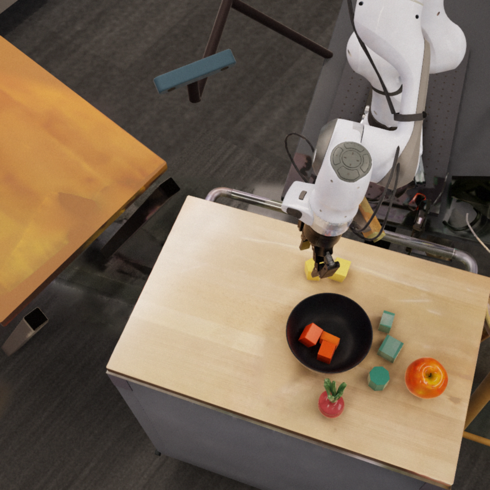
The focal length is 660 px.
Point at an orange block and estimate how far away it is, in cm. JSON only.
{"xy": [312, 331], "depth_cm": 133.5}
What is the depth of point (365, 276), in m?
1.442
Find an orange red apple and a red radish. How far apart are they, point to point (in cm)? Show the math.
Orange red apple: at (427, 385), depth: about 123.4 cm
Red radish: at (329, 399), depth: about 118.8 cm
Difference in the image plane: about 18.8 cm
Depth difference = 123.4 - 118.8 = 4.6 cm
Distance = sqrt(difference in the image plane^2 + depth difference^2) = sqrt(18.8^2 + 4.6^2) = 19.4 cm
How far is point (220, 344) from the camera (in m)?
1.375
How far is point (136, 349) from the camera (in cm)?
137.7
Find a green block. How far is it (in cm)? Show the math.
Location: (376, 381)
Opposite edges: (370, 387), (385, 369)
Size in pixels = sqrt((385 - 370)^2 + (387 - 369)^2) = 23 px
Actual size: about 4.9 cm
Distance = focal length * actual size / size in pixels = 660 * 4.9 / 23 = 140.6 cm
